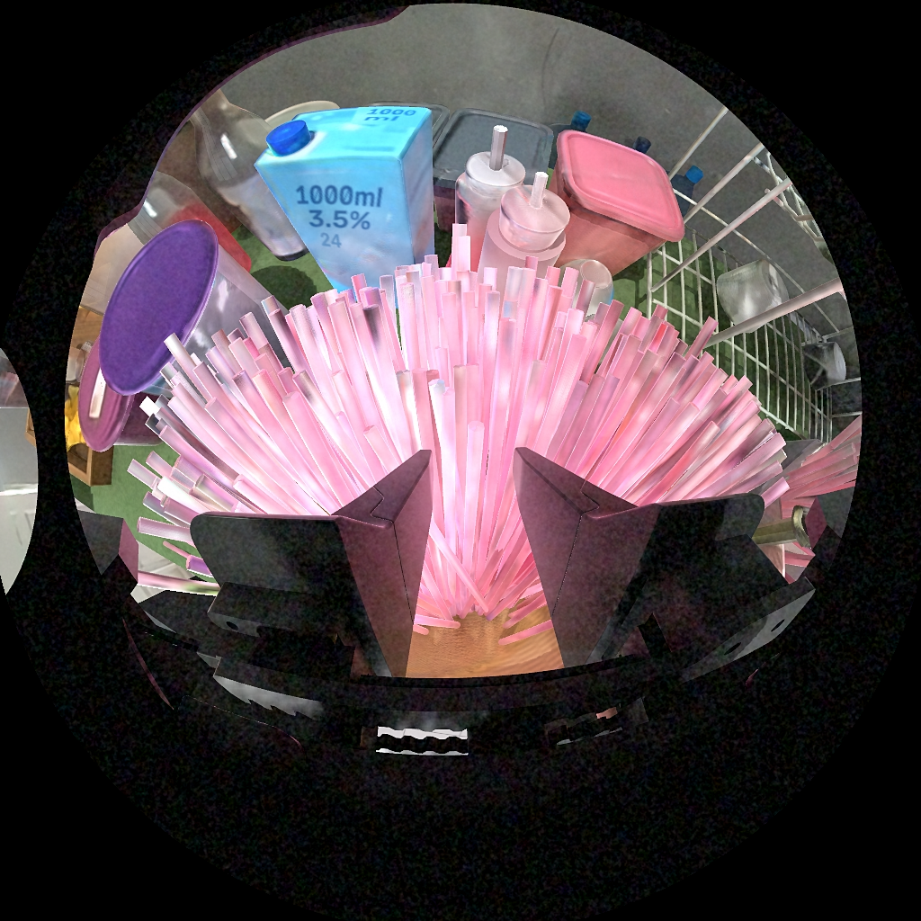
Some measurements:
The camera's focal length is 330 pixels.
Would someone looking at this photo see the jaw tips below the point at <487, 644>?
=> No.
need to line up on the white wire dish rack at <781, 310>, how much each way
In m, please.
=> Getting the TCP in line with the white wire dish rack at <781, 310> takes 0.175m to the right and 0.078m up.
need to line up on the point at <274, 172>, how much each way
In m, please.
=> Getting the TCP in line with the point at <274, 172> takes 0.111m to the left and 0.148m up.
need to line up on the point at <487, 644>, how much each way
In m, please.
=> Getting the TCP in line with the point at <487, 644> takes 0.020m to the right and 0.203m down.
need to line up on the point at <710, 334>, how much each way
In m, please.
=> Getting the TCP in line with the point at <710, 334> takes 0.124m to the right and 0.052m up.
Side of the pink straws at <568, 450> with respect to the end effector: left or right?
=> The pink straws at <568, 450> are positioned to the gripper's right.
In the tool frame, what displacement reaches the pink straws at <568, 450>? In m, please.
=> In the end effector's own frame, reaching the pink straws at <568, 450> takes a move of 0.051m to the right, 0.015m down and 0.039m forward.
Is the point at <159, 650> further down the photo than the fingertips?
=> Yes.
